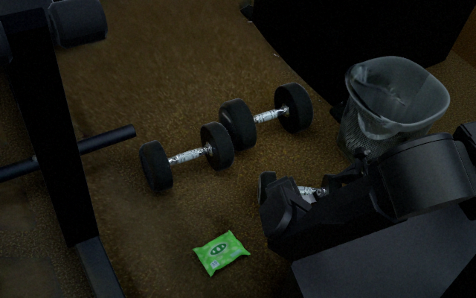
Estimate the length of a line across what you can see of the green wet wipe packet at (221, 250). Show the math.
Physical span: about 12.3 cm
Edge pixels: (201, 262), (239, 241)
Span in the image = sqrt((239 - 201)^2 + (262 - 241)^2) = 43 px
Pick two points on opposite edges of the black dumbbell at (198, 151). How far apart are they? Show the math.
Physical span: about 28.3 cm
Edge pixels: (142, 171), (231, 141)
Span in the image = sqrt((231 - 142)^2 + (171 - 141)^2) = 94 px
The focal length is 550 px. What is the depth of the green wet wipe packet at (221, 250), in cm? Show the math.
Depth = focal length * physical span / span in the image = 550 * 12.3 / 43 = 157.3 cm
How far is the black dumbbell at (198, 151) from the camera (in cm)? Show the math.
Depth = focal length * physical span / span in the image = 550 * 28.3 / 94 = 165.6 cm
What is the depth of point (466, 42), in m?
2.28
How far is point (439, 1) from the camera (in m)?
1.79
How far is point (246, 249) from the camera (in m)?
1.57
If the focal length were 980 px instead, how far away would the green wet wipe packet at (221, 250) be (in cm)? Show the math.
Depth = focal length * physical span / span in the image = 980 * 12.3 / 43 = 280.3 cm
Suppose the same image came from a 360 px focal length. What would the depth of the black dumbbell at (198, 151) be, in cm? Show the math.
Depth = focal length * physical span / span in the image = 360 * 28.3 / 94 = 108.4 cm
